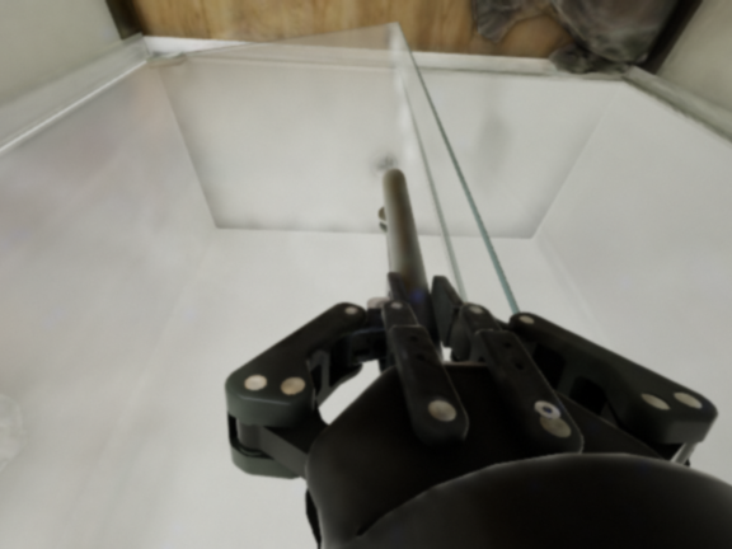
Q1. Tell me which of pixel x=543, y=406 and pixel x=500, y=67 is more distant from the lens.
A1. Pixel x=500, y=67 is farther.

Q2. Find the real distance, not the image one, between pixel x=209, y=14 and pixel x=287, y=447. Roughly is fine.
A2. That's roughly 124 cm.

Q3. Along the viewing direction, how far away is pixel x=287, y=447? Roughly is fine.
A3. Its depth is about 8 cm.

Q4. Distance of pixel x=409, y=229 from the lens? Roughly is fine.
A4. Close to 20 cm.

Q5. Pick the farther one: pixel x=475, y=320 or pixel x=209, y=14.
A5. The farther one is pixel x=209, y=14.

